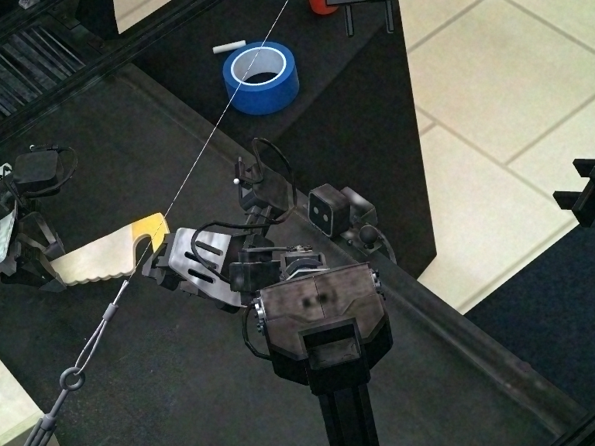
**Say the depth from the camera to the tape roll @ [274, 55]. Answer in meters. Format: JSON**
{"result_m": 2.61}

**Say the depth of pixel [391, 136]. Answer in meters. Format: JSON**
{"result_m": 2.82}

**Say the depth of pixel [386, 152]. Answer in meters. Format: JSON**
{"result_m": 2.82}

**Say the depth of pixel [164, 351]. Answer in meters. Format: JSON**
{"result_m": 2.06}

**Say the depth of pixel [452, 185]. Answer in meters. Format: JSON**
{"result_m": 3.21}

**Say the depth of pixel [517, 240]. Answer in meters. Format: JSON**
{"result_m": 3.10}

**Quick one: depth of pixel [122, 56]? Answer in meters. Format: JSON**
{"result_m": 2.39}

